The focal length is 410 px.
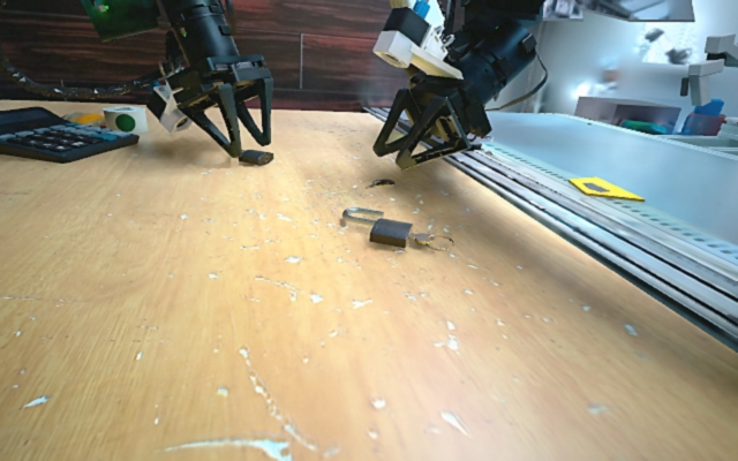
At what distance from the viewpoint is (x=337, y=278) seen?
0.26 meters

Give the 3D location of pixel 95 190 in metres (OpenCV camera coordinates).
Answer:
(-0.251, -0.037, 0.372)

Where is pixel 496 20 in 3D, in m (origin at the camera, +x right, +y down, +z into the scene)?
(0.141, -0.233, 0.450)

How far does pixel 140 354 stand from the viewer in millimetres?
190

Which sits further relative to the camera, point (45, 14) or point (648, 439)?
point (45, 14)

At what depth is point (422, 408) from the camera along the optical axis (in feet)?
0.56

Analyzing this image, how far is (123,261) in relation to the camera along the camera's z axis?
0.27m

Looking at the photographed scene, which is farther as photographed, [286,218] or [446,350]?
[286,218]

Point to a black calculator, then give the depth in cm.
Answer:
[36,127], 50.4 cm

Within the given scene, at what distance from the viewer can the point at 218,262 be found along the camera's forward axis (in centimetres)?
27.2

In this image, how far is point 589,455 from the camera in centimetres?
15.8

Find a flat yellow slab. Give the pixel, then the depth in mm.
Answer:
(602, 190), 445 mm

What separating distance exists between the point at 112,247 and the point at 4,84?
74.9 centimetres

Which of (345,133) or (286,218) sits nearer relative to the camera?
(286,218)

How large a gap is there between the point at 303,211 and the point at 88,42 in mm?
692

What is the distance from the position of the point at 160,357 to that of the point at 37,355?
0.178 ft

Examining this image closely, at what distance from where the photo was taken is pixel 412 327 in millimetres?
221

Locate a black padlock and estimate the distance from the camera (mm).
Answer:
[382,231], 307 mm

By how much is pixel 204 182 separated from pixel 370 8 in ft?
2.09

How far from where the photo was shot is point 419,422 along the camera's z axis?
0.544 feet
